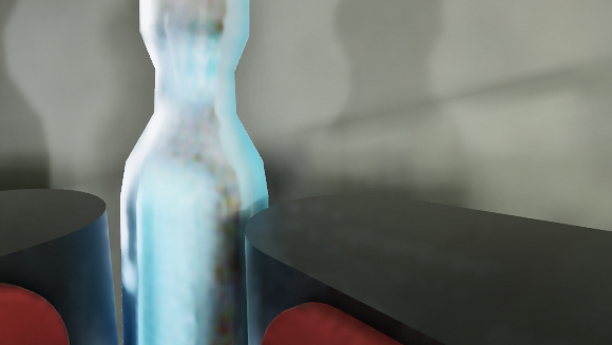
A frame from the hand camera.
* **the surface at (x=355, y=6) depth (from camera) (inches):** 4
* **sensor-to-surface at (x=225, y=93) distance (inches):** 3
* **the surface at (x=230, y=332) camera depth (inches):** 3
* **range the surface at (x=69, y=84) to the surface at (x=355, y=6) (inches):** 2
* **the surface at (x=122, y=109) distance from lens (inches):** 4
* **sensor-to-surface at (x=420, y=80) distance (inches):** 4
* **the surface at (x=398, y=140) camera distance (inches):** 4
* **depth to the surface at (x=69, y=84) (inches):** 4
